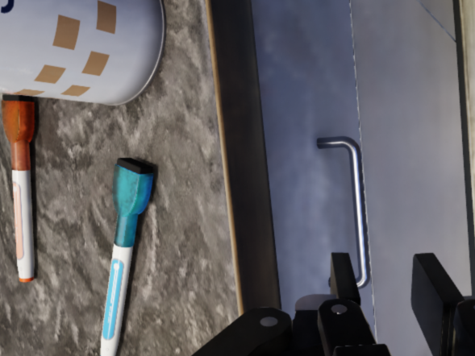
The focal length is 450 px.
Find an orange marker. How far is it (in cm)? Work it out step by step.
Location: (21, 203)
Endpoints: (19, 141), (27, 281)
Span in the image = √((27 − 19)² + (281 − 141)²) = 140 px
Real span ≈ 9.1 cm
Depth = focal length × real span ÷ span in the image = 450 × 9.1 ÷ 140 = 29.2 cm
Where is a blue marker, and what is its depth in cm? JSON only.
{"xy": [122, 279], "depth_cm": 24.5}
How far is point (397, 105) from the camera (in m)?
0.492
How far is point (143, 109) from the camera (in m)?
0.234
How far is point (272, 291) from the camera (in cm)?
24.1
